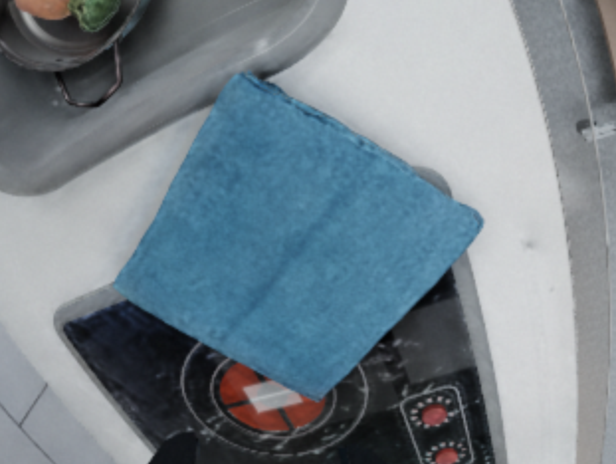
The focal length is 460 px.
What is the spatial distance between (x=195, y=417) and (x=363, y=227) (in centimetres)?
13.7

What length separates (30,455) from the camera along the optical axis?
0.637 feet

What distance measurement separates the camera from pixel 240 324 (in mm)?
188

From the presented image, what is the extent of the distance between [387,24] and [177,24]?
0.113m

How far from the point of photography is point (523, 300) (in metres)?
0.188

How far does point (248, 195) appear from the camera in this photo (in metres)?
0.164

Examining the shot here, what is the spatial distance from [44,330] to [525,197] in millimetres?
236

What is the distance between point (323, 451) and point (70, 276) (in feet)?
0.518

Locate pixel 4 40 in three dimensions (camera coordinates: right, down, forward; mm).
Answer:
(-150, -102, 187)

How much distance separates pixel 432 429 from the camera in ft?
0.712

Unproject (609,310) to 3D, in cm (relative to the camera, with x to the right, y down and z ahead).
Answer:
(11.5, 2.6, 14.9)

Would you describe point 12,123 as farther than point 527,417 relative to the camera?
No

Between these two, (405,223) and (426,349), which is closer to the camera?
(405,223)

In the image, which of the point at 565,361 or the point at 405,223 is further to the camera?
the point at 565,361

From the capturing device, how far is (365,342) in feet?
0.613

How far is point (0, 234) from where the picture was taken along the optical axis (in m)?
0.188

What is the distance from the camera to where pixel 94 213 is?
0.182 meters

